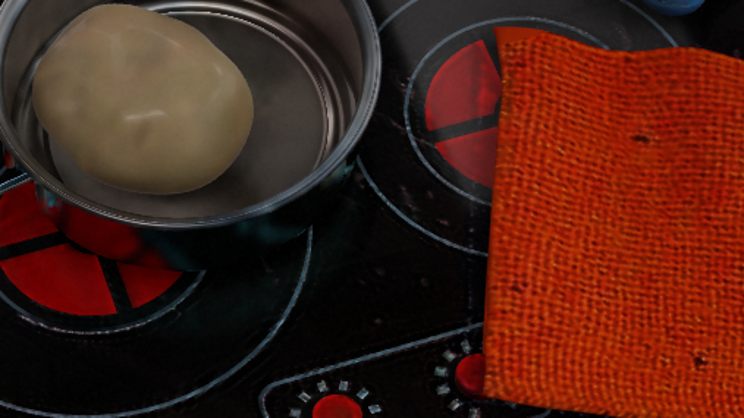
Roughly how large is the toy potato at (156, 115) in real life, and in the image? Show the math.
Physical span ≈ 5.2 cm
Edges: (64, 29), (220, 174)
Span in pixels = √((220 - 64)² + (174 - 29)²) = 213 px
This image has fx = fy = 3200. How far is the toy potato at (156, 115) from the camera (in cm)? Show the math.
Distance = focal length · physical span / span in pixels = 3200 · 5.2 / 213 = 78.1 cm
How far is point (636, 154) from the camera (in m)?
0.802
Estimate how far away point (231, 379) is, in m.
0.767
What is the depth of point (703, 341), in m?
0.767
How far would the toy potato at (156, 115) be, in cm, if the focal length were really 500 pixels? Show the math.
Distance = focal length · physical span / span in pixels = 500 · 5.2 / 213 = 12.2 cm
